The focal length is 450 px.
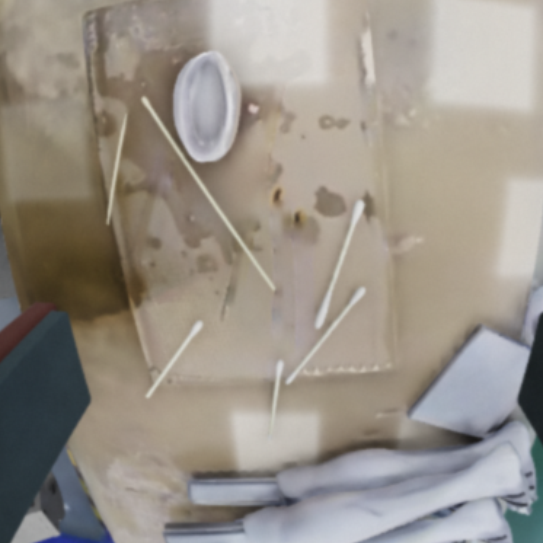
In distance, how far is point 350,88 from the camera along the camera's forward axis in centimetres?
18.6

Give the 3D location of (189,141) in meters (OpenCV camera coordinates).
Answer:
(-0.036, -0.055, 0.185)

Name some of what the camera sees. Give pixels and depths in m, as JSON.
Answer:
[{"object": "small white dish", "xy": [195, 86], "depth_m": 0.182}, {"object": "white leg model", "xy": [288, 524], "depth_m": 0.226}, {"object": "stained sheet", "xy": [328, 155], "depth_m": 0.198}]

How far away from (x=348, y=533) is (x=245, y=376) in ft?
0.347

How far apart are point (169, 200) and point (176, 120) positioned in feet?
0.142

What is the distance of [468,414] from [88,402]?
9.41 inches

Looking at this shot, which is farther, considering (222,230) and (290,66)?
(222,230)

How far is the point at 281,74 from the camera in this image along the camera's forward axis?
185 mm

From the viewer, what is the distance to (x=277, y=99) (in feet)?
0.623

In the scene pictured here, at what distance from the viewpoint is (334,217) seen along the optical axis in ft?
0.687

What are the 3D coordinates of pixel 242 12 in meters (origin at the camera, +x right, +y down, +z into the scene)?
(-0.015, -0.115, 0.175)

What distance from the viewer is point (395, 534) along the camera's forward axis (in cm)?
24.0

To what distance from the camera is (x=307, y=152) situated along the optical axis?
198 millimetres

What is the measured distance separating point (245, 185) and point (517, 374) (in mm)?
192

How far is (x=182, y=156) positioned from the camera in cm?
20.1

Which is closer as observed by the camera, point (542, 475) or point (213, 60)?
point (213, 60)

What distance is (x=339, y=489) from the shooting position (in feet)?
0.785

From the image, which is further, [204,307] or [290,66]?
[204,307]
